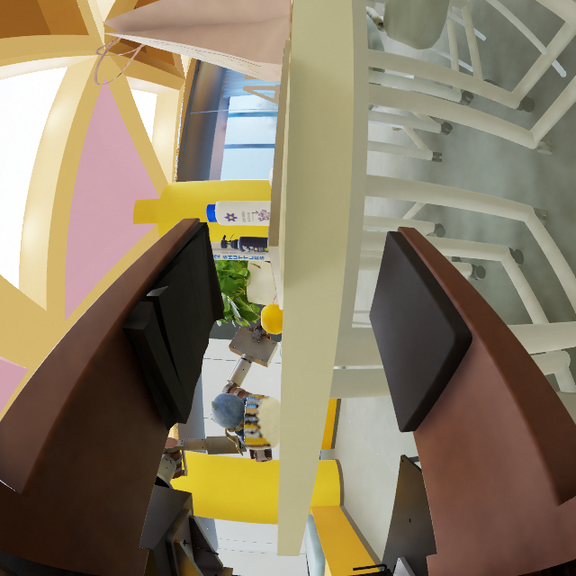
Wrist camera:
Compute the depth of point (385, 355) in camera coordinates. In cm, please. Leave out the unit.
6

depth of point (189, 19)
In cm, please. Leave out the unit.
19

how much deeper in the frame is the dark blue pump bottle near (260, 246) than the blue plush toy near (229, 409)
In cm, please. Leave out the unit.
51

Depth check: is the pink gift bag near (216, 25) in front of point (233, 217) from the camera's point of view? (yes/no)
Yes

The white bottle near (253, 213) or point (31, 446), which one's closer?
point (31, 446)

What distance separates point (285, 89) from the camera in cm? Leave out the unit.
8

Please estimate how far the pink gift bag near (216, 25) lies from the blue plush toy near (229, 409). In cm, please. Leave out the unit.
55

Report the point-to-point distance between the white bottle near (253, 213) and the dark blue pump bottle near (260, 246). In cm, please. Leave out the unit.
30

